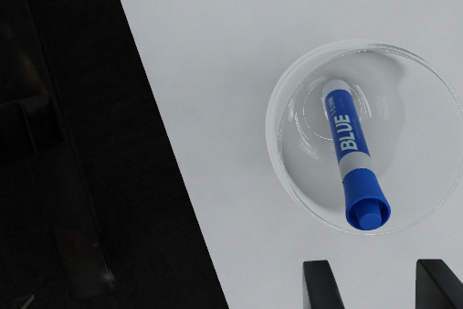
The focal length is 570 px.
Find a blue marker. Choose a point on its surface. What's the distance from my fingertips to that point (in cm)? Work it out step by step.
Where the fingertips would meet: pixel (370, 291), depth ≈ 16.4 cm
Blue marker: pixel (344, 131), depth ≈ 28.8 cm
Forward = object depth − fingertip depth = 28.8 − 16.4 = 12.4 cm
Right of the fingertips ≈ 1.4 cm
Down from the fingertips ≈ -4.4 cm
Total distance = √(forward² + right² + down²) = √(12.4² + 1.4² + (-4.4)²) = 13.2 cm
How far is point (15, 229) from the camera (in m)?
1.02
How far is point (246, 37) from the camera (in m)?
0.35
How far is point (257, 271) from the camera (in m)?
0.37
